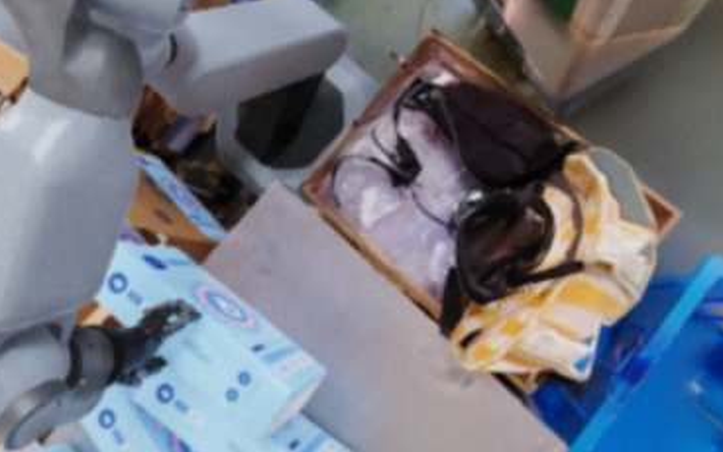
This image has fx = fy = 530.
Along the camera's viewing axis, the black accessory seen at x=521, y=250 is 748 millimetres out.
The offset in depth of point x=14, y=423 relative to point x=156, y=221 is -649 millimetres.
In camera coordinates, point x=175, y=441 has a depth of 911 millimetres.
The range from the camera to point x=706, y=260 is 1173 millimetres.
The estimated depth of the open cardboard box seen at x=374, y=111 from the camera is 951 millimetres.
